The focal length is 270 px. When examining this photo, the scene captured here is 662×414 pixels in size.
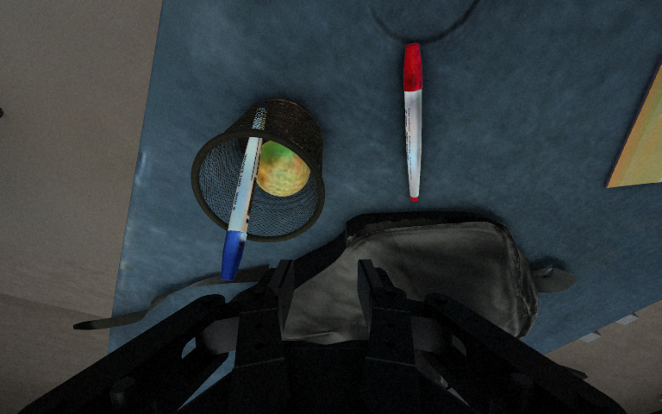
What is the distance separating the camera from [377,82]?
226 millimetres

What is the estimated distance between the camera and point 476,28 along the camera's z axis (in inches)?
8.00

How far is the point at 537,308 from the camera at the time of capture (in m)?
0.36

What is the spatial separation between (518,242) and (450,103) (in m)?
0.21

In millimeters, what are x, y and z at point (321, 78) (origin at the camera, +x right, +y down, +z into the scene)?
(-8, -108, 224)

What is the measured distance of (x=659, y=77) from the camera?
0.716 ft

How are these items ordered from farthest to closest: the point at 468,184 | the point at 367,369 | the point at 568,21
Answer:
1. the point at 468,184
2. the point at 568,21
3. the point at 367,369

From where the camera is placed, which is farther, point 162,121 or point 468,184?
point 468,184

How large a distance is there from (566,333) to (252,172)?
0.57 m

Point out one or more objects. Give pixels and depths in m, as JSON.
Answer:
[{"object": "white marker", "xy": [413, 171], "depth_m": 0.260}, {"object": "black mesh pen cup", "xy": [302, 130], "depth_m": 0.193}]

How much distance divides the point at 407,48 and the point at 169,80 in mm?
197

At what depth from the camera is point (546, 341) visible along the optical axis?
0.47 metres

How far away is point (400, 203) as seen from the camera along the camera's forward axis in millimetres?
298

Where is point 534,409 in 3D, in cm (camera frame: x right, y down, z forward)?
(5.1, 5.1, 6.7)

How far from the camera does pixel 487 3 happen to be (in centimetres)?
19.4

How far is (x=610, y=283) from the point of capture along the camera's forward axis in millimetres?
374

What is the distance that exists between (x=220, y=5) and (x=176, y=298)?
0.39 meters

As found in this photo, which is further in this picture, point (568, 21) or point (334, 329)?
point (334, 329)
